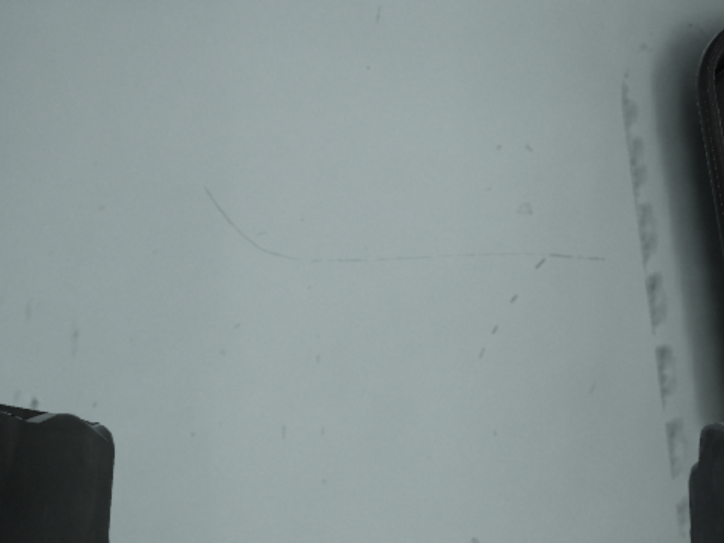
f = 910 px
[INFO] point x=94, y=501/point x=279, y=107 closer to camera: point x=94, y=501
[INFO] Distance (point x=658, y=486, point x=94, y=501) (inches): 12
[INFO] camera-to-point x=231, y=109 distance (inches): 15
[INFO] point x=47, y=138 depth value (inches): 14
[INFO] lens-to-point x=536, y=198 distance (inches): 15
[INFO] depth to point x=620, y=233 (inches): 15
